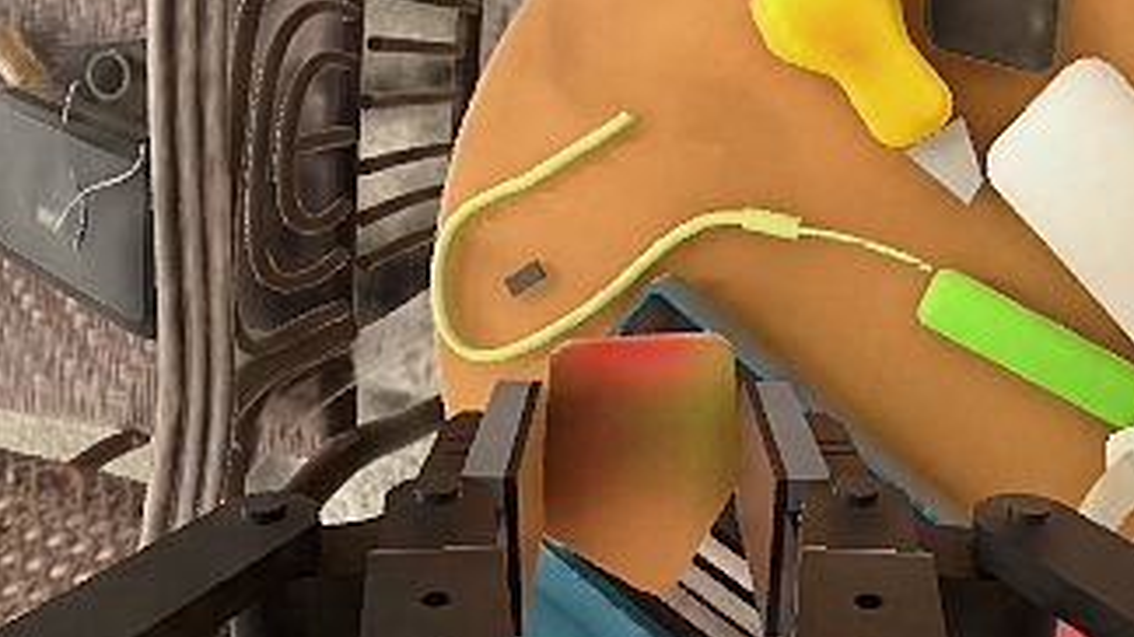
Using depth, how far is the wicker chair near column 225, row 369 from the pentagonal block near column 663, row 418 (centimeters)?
About 48.1cm.

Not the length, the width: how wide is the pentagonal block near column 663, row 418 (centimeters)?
About 2.9cm.

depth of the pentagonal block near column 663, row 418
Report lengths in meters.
About 0.154m.

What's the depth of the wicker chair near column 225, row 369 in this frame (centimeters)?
About 58.0cm.

